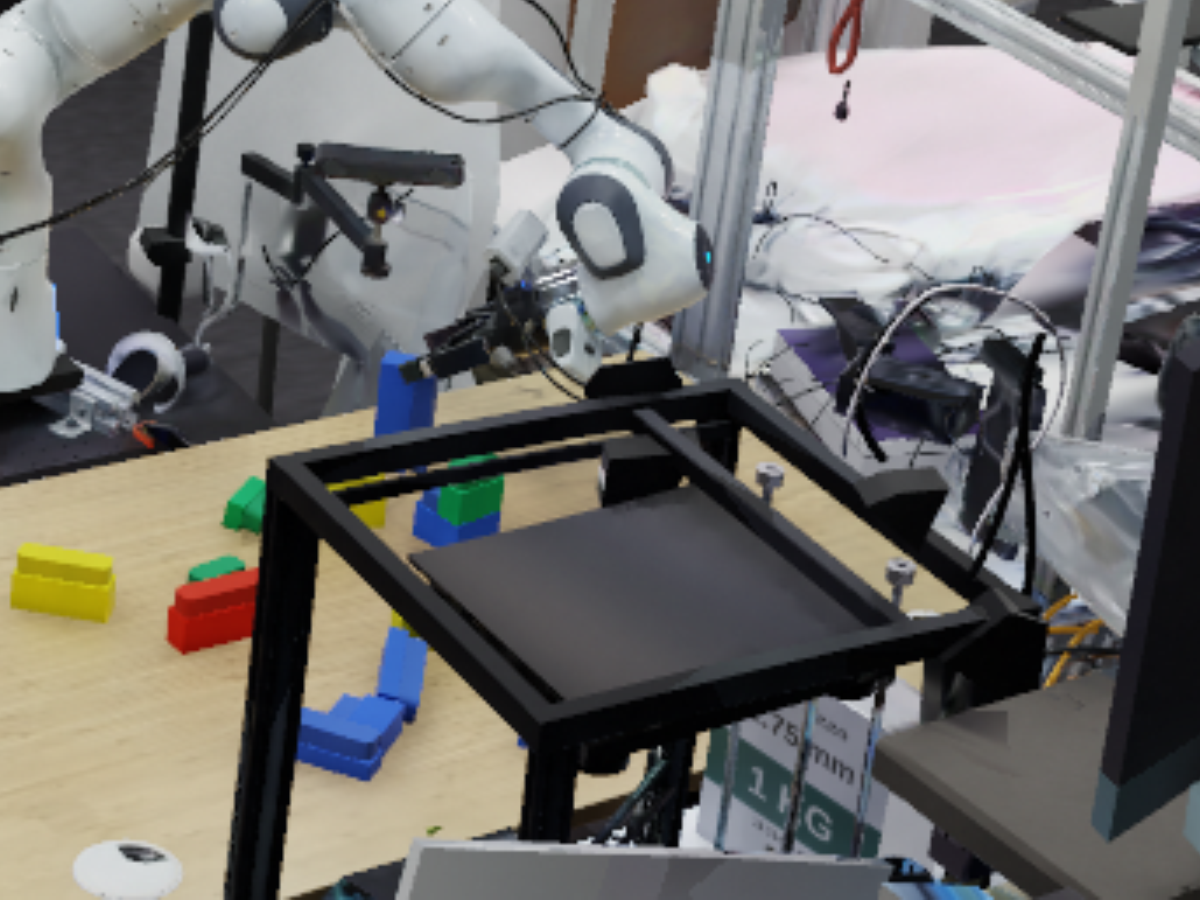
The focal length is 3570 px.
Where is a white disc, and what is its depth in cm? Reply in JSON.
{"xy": [96, 873], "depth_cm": 305.7}
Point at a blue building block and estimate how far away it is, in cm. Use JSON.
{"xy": [337, 751], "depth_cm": 324.4}
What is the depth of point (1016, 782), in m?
2.41
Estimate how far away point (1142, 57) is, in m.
3.54
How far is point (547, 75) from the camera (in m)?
3.68
